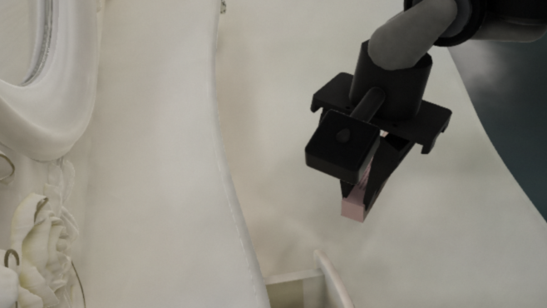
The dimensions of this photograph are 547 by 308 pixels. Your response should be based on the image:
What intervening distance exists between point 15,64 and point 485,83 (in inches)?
67.77

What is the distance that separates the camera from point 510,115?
1.935m

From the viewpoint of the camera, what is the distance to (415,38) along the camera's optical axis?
0.493 metres

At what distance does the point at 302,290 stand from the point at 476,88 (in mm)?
1600

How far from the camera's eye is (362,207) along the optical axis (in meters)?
0.602

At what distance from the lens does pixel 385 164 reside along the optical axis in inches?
21.69

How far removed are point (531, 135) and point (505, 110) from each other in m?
0.119

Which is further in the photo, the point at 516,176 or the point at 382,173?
the point at 516,176

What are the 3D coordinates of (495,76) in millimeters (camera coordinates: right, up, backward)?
(659, 230, -2070)

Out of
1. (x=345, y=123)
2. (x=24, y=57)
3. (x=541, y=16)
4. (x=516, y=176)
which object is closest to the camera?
(x=541, y=16)

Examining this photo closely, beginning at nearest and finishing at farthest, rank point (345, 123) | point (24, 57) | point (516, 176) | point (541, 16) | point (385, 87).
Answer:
1. point (541, 16)
2. point (345, 123)
3. point (385, 87)
4. point (24, 57)
5. point (516, 176)

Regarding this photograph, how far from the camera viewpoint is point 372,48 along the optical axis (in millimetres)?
523

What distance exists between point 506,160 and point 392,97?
4.505 feet

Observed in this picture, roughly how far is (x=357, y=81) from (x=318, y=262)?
5.84 inches

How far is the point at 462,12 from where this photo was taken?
0.479 m

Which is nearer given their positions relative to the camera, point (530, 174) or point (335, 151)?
point (335, 151)

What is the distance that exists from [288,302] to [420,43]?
236mm

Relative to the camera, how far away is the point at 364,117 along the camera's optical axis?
0.507 metres

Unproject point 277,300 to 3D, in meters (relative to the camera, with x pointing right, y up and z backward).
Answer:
(0.003, -0.121, -0.575)

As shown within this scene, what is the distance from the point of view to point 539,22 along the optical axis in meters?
0.466

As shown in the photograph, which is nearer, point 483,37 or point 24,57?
point 483,37

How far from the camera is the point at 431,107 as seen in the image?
57.5 cm

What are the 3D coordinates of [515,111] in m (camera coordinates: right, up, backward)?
(0.675, 0.119, -1.945)
